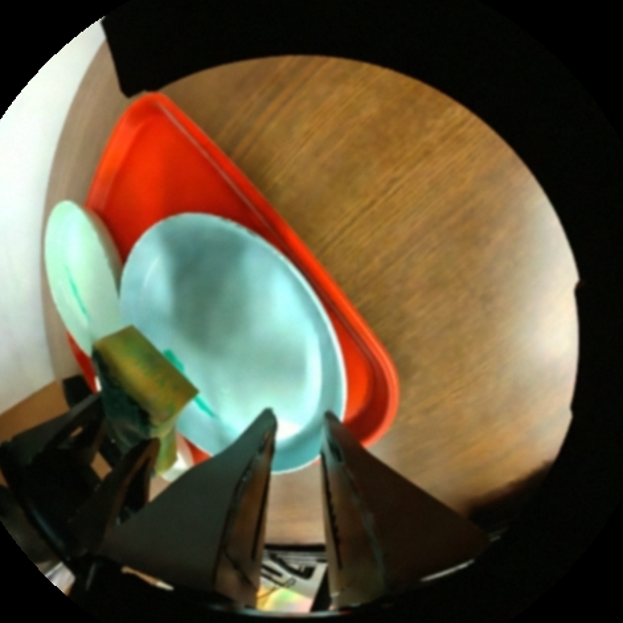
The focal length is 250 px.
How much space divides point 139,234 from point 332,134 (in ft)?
0.522

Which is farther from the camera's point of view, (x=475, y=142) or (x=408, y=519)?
(x=475, y=142)

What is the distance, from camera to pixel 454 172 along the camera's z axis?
0.089 metres

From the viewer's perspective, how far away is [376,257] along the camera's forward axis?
114mm

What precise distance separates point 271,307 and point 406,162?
101 mm

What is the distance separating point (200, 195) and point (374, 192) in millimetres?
102

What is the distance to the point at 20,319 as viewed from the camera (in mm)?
326

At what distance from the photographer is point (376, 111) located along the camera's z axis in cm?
9.1

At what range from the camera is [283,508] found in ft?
0.709

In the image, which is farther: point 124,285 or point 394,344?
point 124,285

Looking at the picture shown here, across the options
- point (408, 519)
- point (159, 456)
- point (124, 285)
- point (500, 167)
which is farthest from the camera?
point (124, 285)

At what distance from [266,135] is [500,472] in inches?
10.61

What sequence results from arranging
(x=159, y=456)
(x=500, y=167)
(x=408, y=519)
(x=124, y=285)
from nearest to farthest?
(x=408, y=519) < (x=500, y=167) < (x=159, y=456) < (x=124, y=285)

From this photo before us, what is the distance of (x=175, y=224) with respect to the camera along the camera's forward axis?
12.4 cm

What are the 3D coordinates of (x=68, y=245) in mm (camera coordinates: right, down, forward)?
(-272, -78, 180)

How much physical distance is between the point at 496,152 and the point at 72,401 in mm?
805

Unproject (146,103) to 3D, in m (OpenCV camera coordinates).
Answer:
(-0.118, -0.153, 0.109)

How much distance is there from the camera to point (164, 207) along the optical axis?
0.144 metres

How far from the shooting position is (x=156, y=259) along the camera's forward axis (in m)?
0.152

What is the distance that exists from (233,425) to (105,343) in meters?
0.123

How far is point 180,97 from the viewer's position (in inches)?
4.59

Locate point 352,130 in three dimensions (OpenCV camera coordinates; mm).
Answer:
(20, -87, 98)

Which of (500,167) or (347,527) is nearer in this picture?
(347,527)
